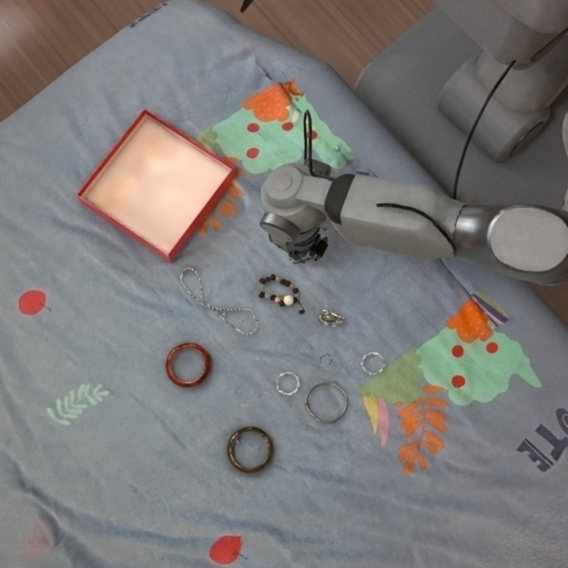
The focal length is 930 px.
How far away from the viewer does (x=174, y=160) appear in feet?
5.587

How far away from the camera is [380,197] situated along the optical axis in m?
1.204

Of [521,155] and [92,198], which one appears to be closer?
[92,198]

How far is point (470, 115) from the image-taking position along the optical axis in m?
1.920

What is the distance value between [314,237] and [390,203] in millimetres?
282

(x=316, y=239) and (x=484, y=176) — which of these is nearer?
(x=316, y=239)

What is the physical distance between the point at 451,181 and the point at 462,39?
1.108 ft

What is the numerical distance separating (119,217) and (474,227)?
75.1cm

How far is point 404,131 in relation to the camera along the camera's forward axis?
1.998 metres

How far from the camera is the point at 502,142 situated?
1896 millimetres

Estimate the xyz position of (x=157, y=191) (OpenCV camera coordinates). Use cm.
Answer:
(-22.9, -16.7, 168.8)

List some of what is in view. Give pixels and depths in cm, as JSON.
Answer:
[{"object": "glossy brown bangle", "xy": [234, 435], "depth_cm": 154.6}, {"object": "red open box", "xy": [148, 176], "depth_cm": 169.6}, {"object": "brown beaded bracelet", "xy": [288, 298], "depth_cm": 161.3}, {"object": "reddish-brown bangle", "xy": [207, 363], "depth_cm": 157.9}]

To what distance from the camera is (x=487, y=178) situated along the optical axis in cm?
195.5

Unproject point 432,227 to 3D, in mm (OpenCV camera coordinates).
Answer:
(187, -71, 1170)

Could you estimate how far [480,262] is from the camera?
115.7cm

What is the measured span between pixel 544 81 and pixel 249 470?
0.957 m

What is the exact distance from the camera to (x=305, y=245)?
144.9 centimetres
